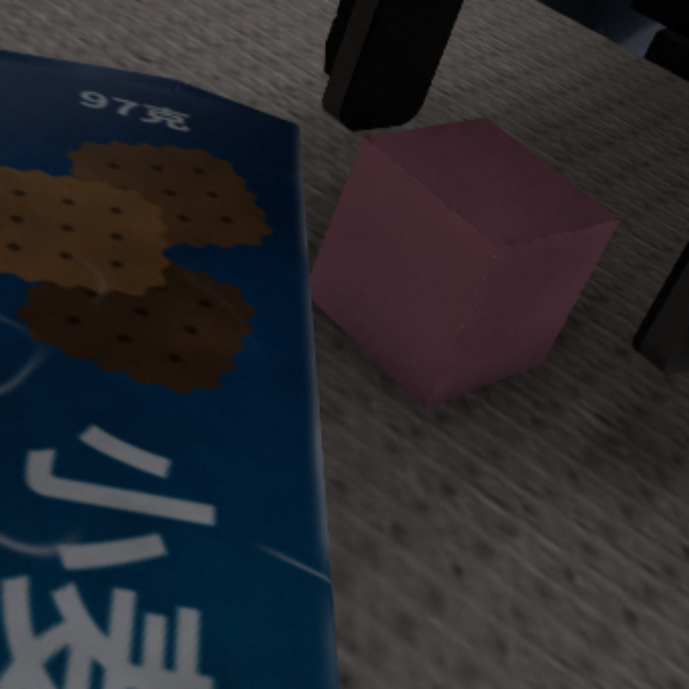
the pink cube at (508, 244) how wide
5.0 centimetres.
